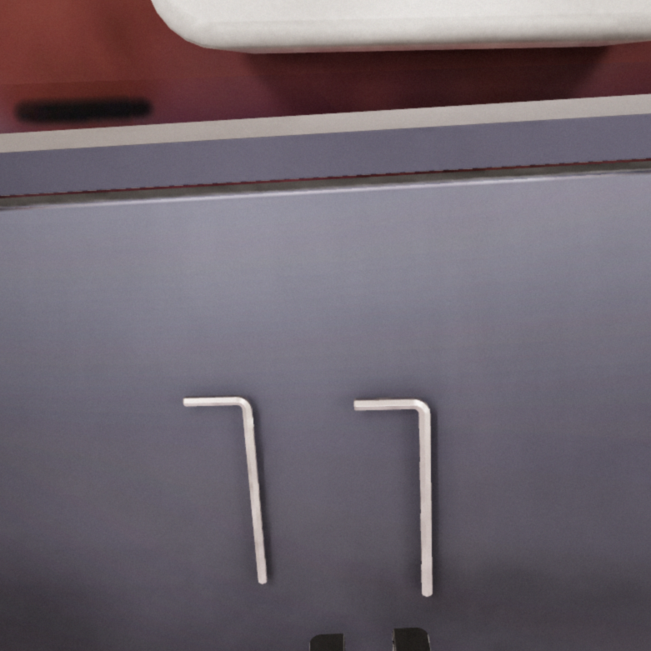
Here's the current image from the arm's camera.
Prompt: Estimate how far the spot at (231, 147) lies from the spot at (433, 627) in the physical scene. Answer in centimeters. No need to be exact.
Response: 14 cm

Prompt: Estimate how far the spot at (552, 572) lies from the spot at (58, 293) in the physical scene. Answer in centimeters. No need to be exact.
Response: 15 cm

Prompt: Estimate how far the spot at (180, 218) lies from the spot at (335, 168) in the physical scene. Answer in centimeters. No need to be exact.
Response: 4 cm

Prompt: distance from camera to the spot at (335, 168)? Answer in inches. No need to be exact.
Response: 7 in

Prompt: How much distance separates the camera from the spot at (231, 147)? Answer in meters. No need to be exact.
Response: 0.18 m

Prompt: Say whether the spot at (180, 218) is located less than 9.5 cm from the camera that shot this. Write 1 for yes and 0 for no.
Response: 0

